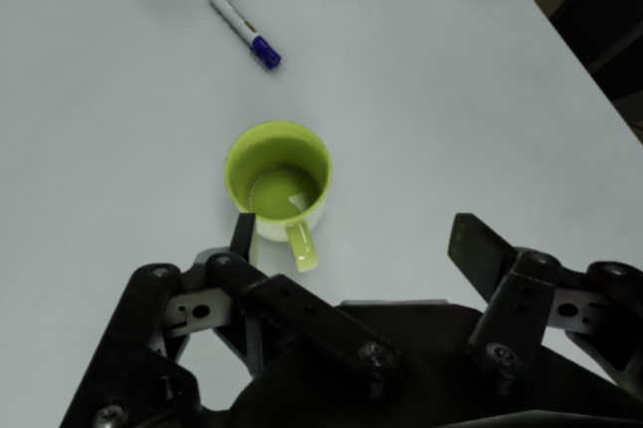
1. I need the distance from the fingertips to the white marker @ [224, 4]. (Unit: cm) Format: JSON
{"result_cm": 36}
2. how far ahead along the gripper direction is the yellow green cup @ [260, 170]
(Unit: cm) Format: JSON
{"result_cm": 20}
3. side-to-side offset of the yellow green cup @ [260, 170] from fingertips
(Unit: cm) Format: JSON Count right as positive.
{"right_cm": -6}
